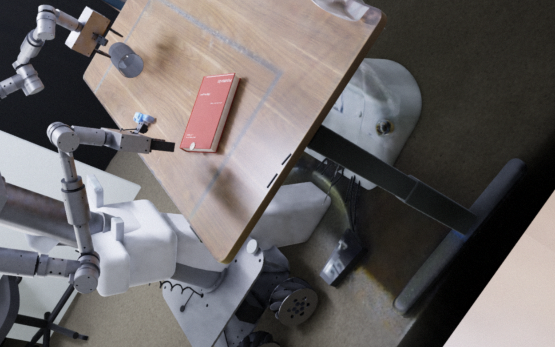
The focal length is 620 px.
<question>depth check: the red book seen at (209, 94) vs the dark grey container seen at (130, 57), which is farther
Reply in plain English.</question>
<answer>Ranking the red book seen at (209, 94) and the dark grey container seen at (130, 57) by depth, the farther comes out as the dark grey container.</answer>
<question>Tell me which of the spot at pixel (239, 223) and the spot at pixel (369, 252) is more distant from the lens. Reply in plain English.</question>
<answer>Between the spot at pixel (239, 223) and the spot at pixel (369, 252), the more distant from the lens is the spot at pixel (369, 252).</answer>
<question>does the camera sit more than 2.3 ft from the spot at pixel (370, 17)
Answer yes or no.</question>
<answer>Yes.</answer>
